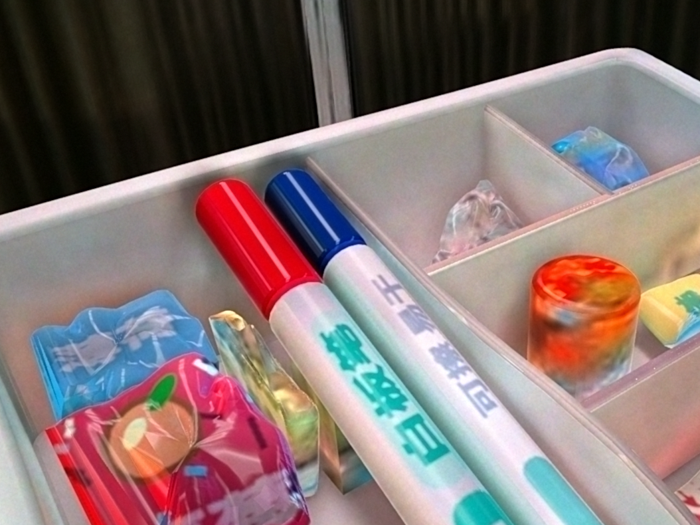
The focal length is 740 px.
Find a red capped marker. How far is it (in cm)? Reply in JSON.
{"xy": [376, 413], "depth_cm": 13.2}
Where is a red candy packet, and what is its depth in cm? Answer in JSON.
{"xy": [197, 435], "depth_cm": 12.9}
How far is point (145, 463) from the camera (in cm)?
12.4
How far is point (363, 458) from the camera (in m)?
0.13
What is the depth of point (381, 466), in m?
0.13
